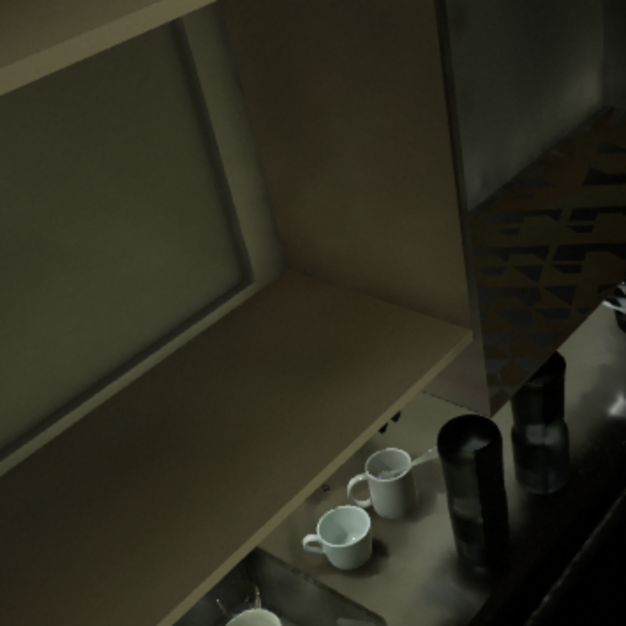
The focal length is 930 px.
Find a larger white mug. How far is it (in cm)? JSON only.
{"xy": [383, 492], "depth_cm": 158.6}
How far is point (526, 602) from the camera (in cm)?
140.3
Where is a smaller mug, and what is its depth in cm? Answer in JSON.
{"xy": [342, 535], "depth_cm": 159.2}
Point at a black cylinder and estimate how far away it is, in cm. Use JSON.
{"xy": [466, 454], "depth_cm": 136.3}
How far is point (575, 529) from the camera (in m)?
1.483
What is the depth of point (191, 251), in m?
1.107
